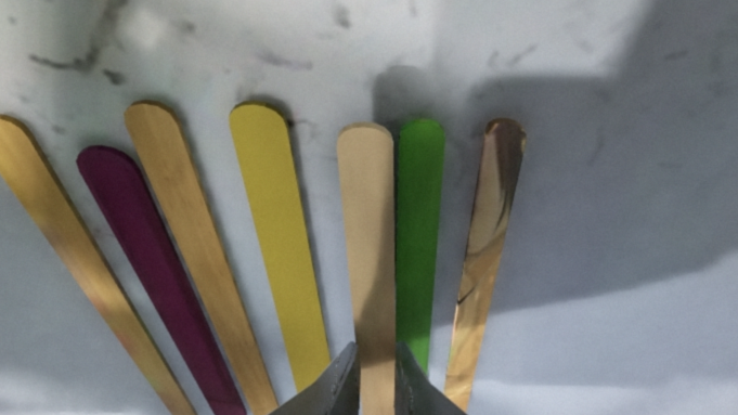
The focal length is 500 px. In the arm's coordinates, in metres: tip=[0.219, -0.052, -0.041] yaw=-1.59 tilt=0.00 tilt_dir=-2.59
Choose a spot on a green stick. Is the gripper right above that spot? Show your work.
Green stick: pixel (427, 164)
Going straight down, the gripper lands at: (376, 309)
Offset right in the image ~ 0.012 m
Offset up in the image ~ 0.053 m
Image right, in the arm's axes = (cos(yaw), sin(yaw)) = (cos(-1.59), sin(-1.59)) = (-0.019, -1.000)
Image up, in the arm's axes = (-sin(yaw), cos(yaw)) = (1.000, -0.019)
Move = offset right * image right + offset up * image up = 0.012 * (-0.019, -1.000) + 0.053 * (1.000, -0.019) = (0.053, -0.013) m
New position = tip + move = (0.219, -0.052) + (0.053, -0.013) = (0.272, -0.065) m
Distance to move = sqrt(0.053**2 + (-0.013)**2) = 0.055 m
Lined up (within 0.02 m)? 0.055 >= 0.02, so no
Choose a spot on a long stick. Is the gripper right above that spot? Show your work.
Long stick: pixel (18, 146)
Going straight down, the gripper lands at: (376, 309)
Offset right in the image ~ -0.075 m
Offset up in the image ~ 0.059 m
Image right, in the arm's axes = (cos(yaw), sin(yaw)) = (cos(-1.59), sin(-1.59)) = (-0.019, -1.000)
Image up, in the arm's axes = (-sin(yaw), cos(yaw)) = (1.000, -0.019)
Move = offset right * image right + offset up * image up = -0.075 * (-0.019, -1.000) + 0.059 * (1.000, -0.019) = (0.060, 0.074) m
New position = tip + move = (0.219, -0.052) + (0.060, 0.074) = (0.279, 0.022) m
Distance to move = sqrt(0.060**2 + 0.074**2) = 0.095 m
Lined up (within 0.02 m)? 0.095 >= 0.02, so no
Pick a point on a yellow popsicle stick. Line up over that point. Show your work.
Yellow popsicle stick: pixel (296, 307)
Going straight down, the gripper lands at: (376, 309)
Offset right in the image ~ -0.023 m
Offset up in the image ~ 0.004 m
Image right, in the arm's axes = (cos(yaw), sin(yaw)) = (cos(-1.59), sin(-1.59)) = (-0.019, -1.000)
Image up, in the arm's axes = (-sin(yaw), cos(yaw)) = (1.000, -0.019)
Move = offset right * image right + offset up * image up = -0.023 * (-0.019, -1.000) + 0.004 * (1.000, -0.019) = (0.004, 0.023) m
New position = tip + move = (0.219, -0.052) + (0.004, 0.023) = (0.223, -0.029) m
Distance to move = sqrt(0.004**2 + 0.023**2) = 0.023 m
Lined up to begin with (within 0.02 m)? 0.023 >= 0.02, so no
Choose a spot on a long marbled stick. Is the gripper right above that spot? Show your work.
Long marbled stick: pixel (476, 293)
Going straight down, the gripper lands at: (376, 309)
Offset right in the image ~ 0.028 m
Offset up in the image ~ 0.011 m
Image right, in the arm's axes = (cos(yaw), sin(yaw)) = (cos(-1.59), sin(-1.59)) = (-0.019, -1.000)
Image up, in the arm's axes = (-sin(yaw), cos(yaw)) = (1.000, -0.019)
Move = offset right * image right + offset up * image up = 0.028 * (-0.019, -1.000) + 0.011 * (1.000, -0.019) = (0.010, -0.028) m
New position = tip + move = (0.219, -0.052) + (0.010, -0.028) = (0.229, -0.080) m
Distance to move = sqrt(0.010**2 + (-0.028)**2) = 0.030 m
Lined up (within 0.02 m)? 0.030 >= 0.02, so no
